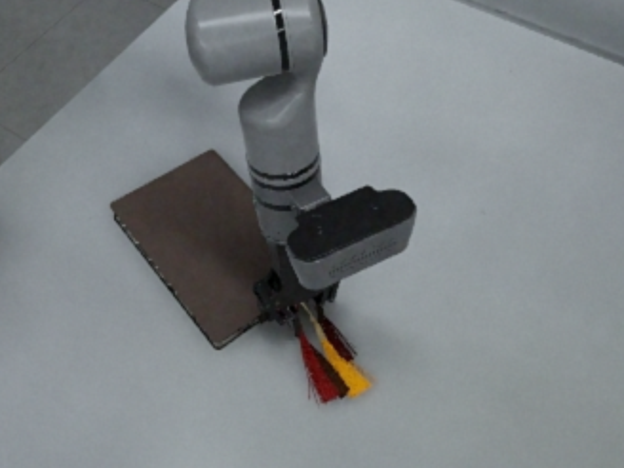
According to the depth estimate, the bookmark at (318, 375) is 70.0cm from the camera.
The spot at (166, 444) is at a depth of 66.4cm.
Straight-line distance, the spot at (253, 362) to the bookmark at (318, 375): 6.7cm.
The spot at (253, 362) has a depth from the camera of 71.1cm.
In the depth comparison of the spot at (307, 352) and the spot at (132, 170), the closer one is the spot at (307, 352).
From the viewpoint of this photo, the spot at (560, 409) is 70.0cm away.
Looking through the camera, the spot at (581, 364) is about 72.5cm away.
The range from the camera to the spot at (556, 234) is 80.3cm.
